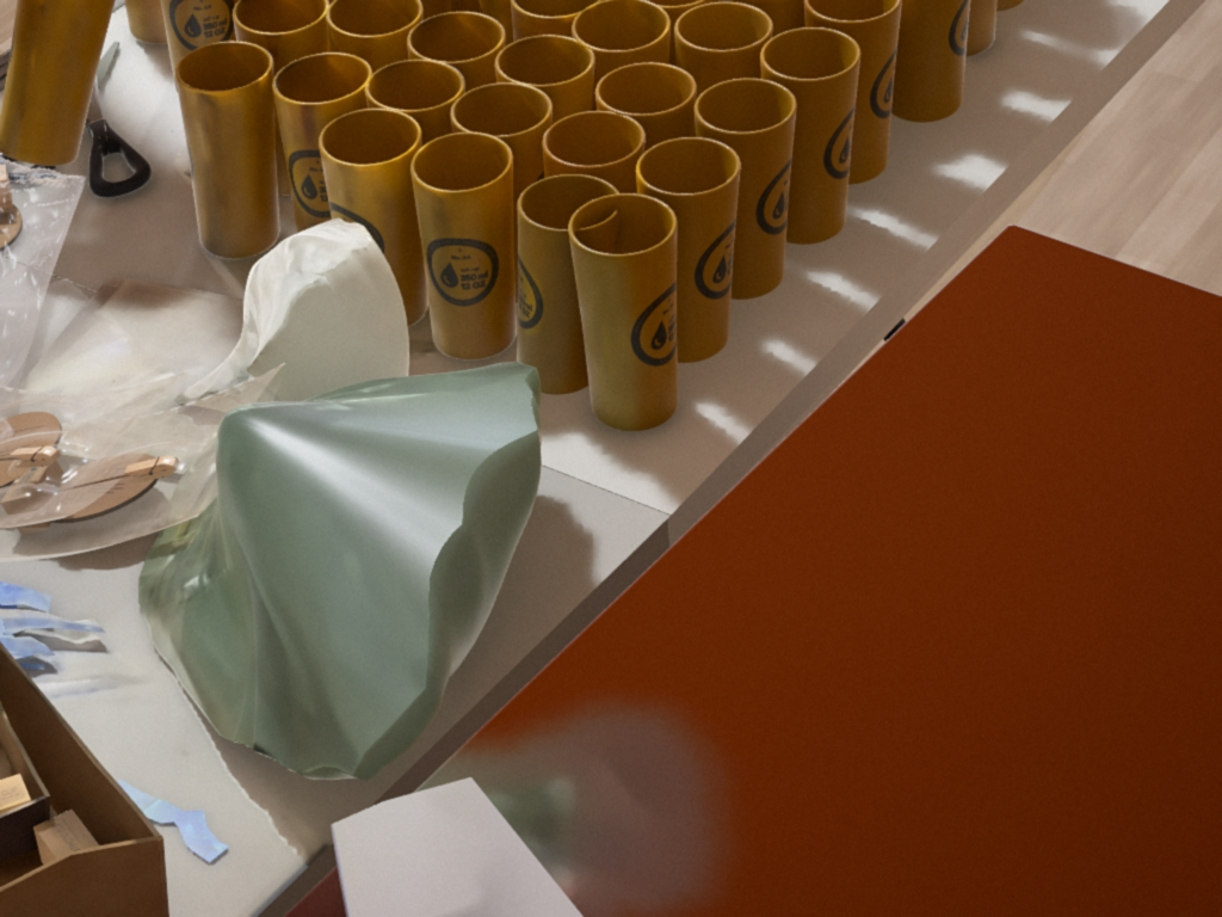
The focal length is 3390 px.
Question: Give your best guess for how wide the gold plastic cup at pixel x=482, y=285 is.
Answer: 0.06 m

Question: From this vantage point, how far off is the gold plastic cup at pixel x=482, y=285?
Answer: 2.17 m

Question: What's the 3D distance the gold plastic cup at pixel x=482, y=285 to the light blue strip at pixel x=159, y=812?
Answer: 0.45 m

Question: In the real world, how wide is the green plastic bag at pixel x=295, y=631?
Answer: 0.18 m

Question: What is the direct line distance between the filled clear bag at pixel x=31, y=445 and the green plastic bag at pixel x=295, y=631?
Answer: 0.27 m

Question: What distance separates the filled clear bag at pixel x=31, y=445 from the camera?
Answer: 2.07 m

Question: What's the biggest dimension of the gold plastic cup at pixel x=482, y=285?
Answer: 0.15 m

